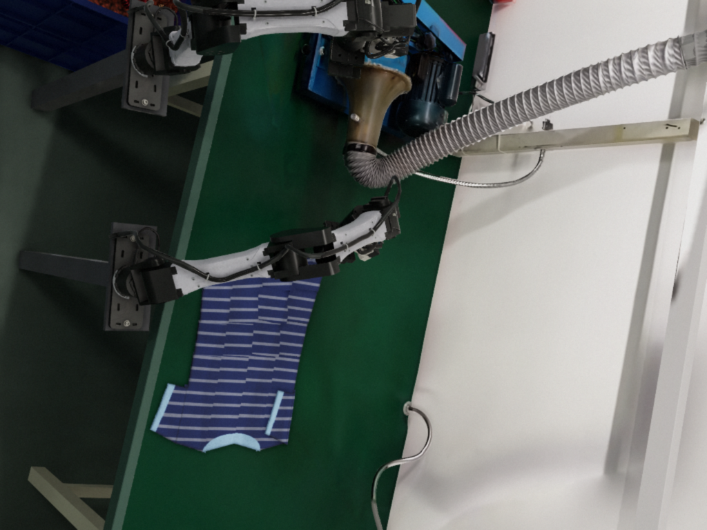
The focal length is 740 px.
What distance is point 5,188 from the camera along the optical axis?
2096 mm

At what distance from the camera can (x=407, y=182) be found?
2026 mm

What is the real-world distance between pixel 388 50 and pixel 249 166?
48.7cm

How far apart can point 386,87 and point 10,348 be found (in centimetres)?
131.6

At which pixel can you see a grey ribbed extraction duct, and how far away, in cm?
[368,176], 170.7 cm

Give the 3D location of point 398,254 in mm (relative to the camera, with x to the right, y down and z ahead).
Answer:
(121, -27, 2020)

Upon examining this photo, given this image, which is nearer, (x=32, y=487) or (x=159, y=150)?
(x=32, y=487)

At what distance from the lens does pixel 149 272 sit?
143.3 cm

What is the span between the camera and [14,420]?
214.6 centimetres

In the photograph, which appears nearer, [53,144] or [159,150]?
[53,144]

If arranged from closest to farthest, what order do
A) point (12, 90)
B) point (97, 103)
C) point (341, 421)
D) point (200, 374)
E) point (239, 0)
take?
point (239, 0)
point (200, 374)
point (341, 421)
point (12, 90)
point (97, 103)

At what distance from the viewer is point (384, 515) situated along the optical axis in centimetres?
204.4

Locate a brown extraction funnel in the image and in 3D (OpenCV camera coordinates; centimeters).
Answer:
(375, 84), at (5.1, -40.8, 167.9)

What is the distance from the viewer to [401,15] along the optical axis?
1277 millimetres

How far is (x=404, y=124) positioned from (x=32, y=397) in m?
1.33

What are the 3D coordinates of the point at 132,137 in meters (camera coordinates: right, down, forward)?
(-0.691, -0.398, 2.317)

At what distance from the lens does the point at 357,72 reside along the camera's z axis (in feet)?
4.66

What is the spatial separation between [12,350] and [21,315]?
0.340 ft

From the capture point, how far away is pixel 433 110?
71.79 inches
